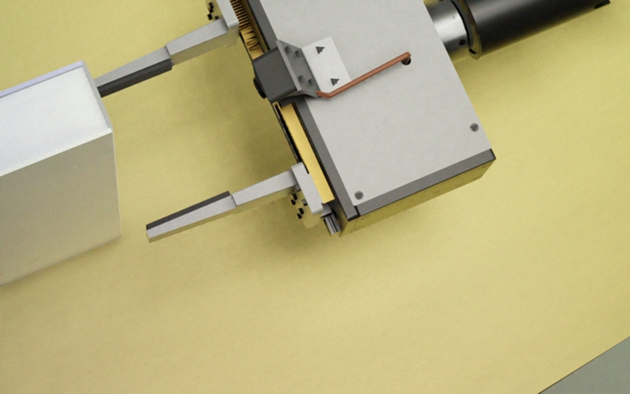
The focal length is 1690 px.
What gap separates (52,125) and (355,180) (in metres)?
0.174

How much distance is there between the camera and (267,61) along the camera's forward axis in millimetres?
820

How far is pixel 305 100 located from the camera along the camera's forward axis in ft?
2.776

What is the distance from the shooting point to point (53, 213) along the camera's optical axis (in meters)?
0.832

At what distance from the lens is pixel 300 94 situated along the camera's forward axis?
32.86 inches

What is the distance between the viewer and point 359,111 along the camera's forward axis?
2.780ft

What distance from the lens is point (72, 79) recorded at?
73.4 cm

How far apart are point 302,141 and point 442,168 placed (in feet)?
0.233

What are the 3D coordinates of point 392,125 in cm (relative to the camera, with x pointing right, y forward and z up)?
(3.9, 84.7, 3.6)

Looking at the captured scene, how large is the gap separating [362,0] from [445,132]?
0.080m

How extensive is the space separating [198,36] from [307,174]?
91mm

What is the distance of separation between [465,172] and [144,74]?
170 millimetres

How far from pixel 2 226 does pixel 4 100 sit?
103 millimetres

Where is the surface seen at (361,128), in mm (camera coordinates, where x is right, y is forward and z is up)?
(23, 846, 34)

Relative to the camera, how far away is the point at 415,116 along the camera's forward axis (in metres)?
0.849

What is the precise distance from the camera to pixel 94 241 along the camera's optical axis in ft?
3.109

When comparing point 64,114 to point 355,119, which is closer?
point 64,114

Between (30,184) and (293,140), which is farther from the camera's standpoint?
(293,140)

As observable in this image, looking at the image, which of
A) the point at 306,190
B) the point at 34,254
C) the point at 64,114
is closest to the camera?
the point at 64,114

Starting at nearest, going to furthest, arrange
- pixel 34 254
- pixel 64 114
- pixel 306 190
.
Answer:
pixel 64 114 → pixel 306 190 → pixel 34 254

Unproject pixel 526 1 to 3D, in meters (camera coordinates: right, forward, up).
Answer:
(0.109, 0.870, 0.100)

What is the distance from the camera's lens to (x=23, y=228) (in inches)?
32.94
